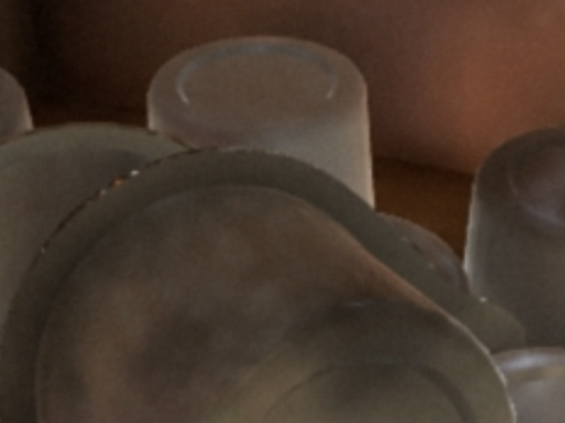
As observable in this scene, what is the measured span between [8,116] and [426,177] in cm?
6.2

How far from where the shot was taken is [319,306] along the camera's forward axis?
84 mm

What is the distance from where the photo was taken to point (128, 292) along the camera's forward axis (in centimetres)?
9.7

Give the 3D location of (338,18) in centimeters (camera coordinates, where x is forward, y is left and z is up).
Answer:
(18.6, -0.8, 2.7)

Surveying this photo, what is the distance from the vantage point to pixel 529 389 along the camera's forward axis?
0.110 meters

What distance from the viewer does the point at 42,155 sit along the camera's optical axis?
139 mm

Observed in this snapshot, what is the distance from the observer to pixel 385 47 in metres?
0.185

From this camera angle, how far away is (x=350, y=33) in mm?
186

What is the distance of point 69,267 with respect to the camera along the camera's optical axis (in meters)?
0.103

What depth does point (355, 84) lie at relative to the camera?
15.8cm

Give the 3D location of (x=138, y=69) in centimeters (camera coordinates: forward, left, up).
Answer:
(20.5, 2.1, 2.1)

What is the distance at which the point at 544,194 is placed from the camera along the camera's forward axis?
13.4 centimetres

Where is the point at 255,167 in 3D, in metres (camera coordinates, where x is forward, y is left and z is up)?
(0.107, 0.002, 0.003)
